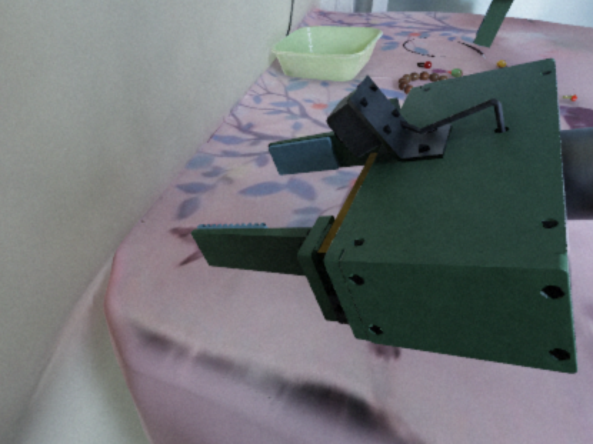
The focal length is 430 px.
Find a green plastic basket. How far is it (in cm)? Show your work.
Position in the image: (299, 50)
Opposite edges: (271, 51), (371, 54)
Apparent size = √((371 − 271)² + (54 − 51)²) = 100 px
True size ≈ 18.8 cm
Distance from the camera = focal length × true size / apparent size = 430 × 18.8 / 100 = 80.8 cm
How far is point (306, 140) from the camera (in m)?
0.275
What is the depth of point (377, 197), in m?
0.170
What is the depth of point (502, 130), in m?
0.175
